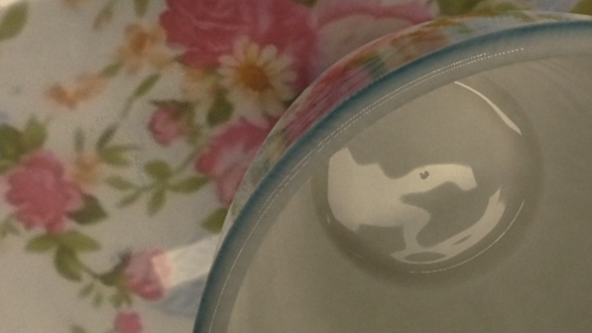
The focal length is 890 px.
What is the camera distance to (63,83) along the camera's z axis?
191 mm

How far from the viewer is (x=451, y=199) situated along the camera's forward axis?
7.55 inches

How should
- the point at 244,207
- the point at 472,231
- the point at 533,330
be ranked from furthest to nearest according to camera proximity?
the point at 472,231 → the point at 533,330 → the point at 244,207

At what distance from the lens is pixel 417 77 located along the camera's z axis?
0.288 feet

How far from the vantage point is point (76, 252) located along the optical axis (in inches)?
7.91

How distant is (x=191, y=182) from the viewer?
19.8cm

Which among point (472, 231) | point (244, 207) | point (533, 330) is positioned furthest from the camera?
point (472, 231)

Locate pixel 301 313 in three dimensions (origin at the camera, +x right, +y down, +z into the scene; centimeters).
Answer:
(0.1, 2.6, 15.9)

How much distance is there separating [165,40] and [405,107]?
53 millimetres

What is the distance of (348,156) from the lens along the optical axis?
18.9cm

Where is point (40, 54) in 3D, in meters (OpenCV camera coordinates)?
(-0.055, -0.024, 0.189)

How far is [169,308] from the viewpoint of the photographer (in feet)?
0.67

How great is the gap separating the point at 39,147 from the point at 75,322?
42 mm

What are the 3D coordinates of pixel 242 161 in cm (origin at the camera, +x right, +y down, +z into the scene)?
(-1.2, -0.1, 19.7)

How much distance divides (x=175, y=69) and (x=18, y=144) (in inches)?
1.51

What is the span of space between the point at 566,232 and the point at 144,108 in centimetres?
9.2

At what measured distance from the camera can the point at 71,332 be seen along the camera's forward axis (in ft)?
0.68

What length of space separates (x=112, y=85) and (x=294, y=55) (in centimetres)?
4.0

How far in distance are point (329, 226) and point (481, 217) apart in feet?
0.11

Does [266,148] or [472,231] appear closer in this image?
[266,148]

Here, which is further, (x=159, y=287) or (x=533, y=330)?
(x=159, y=287)

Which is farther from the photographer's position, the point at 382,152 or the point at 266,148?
the point at 382,152

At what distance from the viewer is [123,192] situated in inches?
7.78
